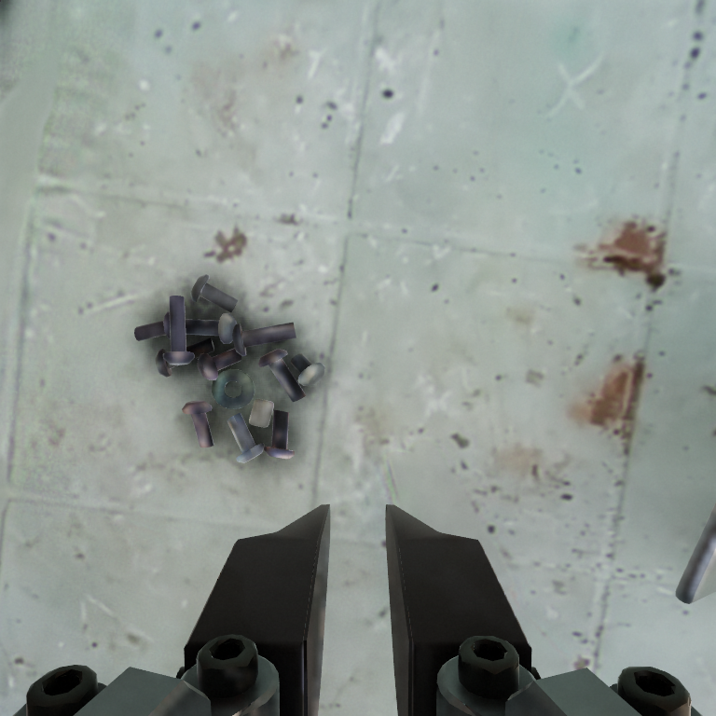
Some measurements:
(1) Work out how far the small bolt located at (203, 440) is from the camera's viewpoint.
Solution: roughly 174 mm
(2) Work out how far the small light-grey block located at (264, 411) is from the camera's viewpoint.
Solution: roughly 174 mm
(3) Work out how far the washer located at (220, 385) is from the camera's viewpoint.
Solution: roughly 175 mm
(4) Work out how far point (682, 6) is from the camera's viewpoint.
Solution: roughly 170 mm
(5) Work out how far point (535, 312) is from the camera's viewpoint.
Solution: roughly 176 mm
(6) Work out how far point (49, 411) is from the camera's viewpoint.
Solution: roughly 178 mm
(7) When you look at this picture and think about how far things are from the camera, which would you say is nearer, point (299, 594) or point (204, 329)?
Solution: point (299, 594)
